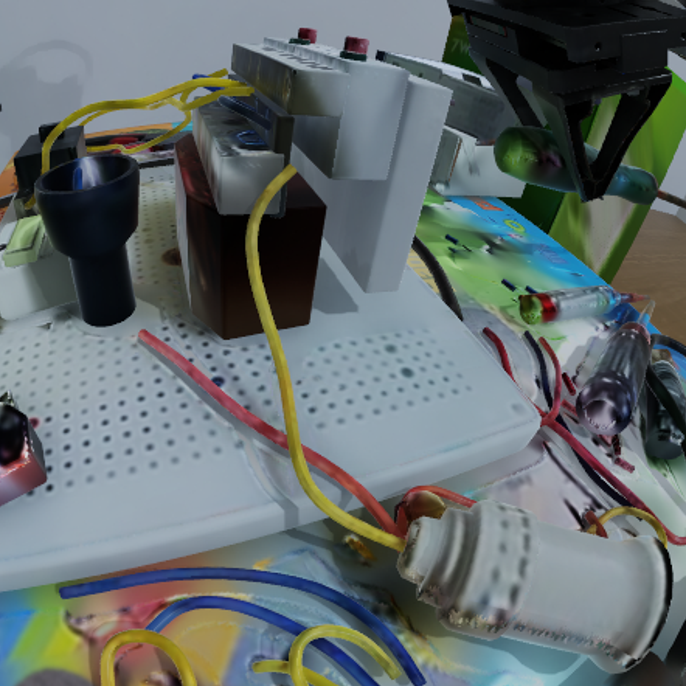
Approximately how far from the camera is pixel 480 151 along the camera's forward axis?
0.30 meters

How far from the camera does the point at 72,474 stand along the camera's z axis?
97mm

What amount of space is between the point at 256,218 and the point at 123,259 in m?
0.06

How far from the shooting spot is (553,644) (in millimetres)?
79

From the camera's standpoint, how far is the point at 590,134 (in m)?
0.30

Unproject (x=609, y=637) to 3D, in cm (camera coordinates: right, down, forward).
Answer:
(6.2, 6.6, 7.4)

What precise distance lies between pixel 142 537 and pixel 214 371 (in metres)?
0.06

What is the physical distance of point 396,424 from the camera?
0.13 m

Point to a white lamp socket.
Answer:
[579,592]

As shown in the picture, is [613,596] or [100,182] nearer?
[613,596]

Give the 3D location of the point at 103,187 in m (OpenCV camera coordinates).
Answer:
(-0.065, -0.044, 0.105)

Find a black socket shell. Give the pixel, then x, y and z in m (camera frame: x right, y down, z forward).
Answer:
(73, 196), at (-0.072, -0.041, 0.102)

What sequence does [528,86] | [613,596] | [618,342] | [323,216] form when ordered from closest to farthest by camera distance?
[613,596] < [323,216] < [618,342] < [528,86]

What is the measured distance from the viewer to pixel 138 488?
0.10 meters

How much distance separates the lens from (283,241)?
128mm

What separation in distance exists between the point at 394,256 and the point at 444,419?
0.05m

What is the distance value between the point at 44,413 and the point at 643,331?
250 millimetres

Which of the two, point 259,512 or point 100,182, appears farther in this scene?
point 100,182

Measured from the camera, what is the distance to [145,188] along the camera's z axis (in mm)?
228
